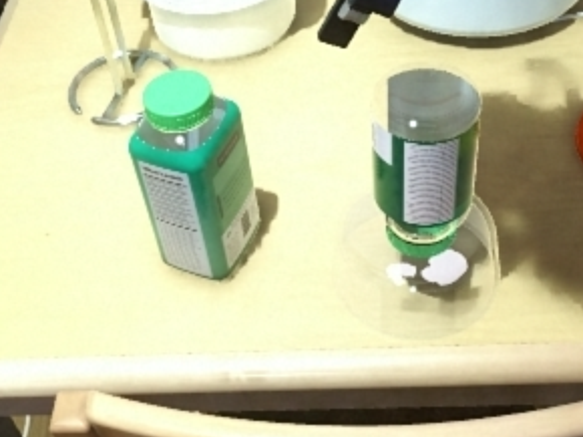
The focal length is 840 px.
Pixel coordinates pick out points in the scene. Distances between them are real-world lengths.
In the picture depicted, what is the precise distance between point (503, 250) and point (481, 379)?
12.9 cm

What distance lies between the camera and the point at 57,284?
80.8 cm

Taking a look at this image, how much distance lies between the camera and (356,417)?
1.023m

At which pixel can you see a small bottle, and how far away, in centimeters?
(409, 103), 60.7 centimeters

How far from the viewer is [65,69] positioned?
1026 mm

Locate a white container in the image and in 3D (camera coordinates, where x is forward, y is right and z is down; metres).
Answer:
(193,25), at (0.969, -0.115, -0.227)

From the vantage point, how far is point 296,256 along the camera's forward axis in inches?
31.77

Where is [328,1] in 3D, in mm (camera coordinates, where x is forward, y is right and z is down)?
(1073, 48, -282)

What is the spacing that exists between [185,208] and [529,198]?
13.37 inches

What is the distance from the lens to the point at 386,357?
731 millimetres

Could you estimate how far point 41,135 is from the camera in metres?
0.949

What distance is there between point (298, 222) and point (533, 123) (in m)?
0.276

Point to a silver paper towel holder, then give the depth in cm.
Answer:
(131,73), 98.7 cm

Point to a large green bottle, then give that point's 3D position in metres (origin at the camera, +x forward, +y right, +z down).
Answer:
(187,212), at (0.723, -0.089, -0.006)

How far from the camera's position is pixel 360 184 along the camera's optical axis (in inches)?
33.87

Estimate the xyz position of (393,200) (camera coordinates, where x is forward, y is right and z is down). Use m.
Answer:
(0.654, 0.078, -0.015)

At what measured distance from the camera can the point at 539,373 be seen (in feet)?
2.363
